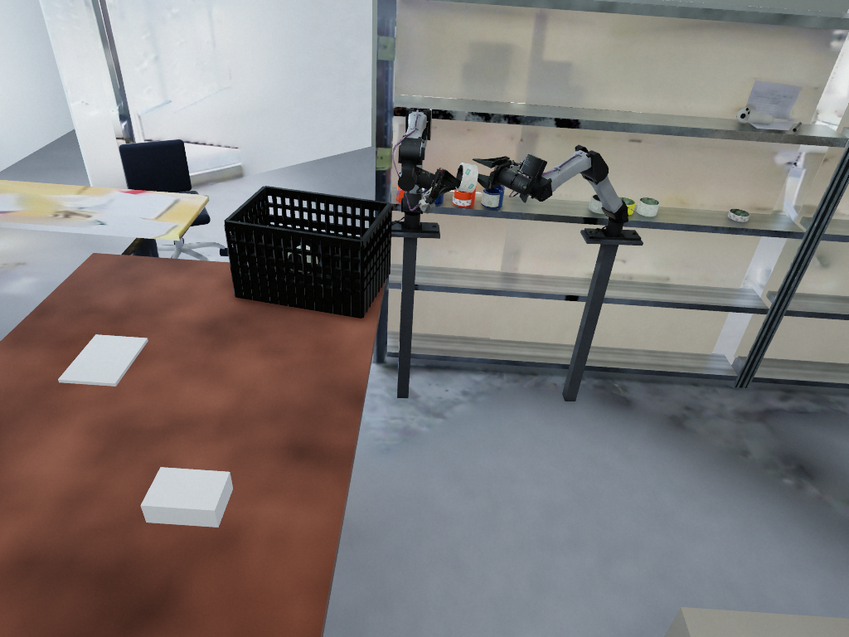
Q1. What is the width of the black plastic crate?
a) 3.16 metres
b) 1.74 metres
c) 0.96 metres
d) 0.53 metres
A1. d) 0.53 metres

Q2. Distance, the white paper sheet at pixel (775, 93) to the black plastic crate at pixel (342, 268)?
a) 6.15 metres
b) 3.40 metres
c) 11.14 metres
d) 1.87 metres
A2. d) 1.87 metres

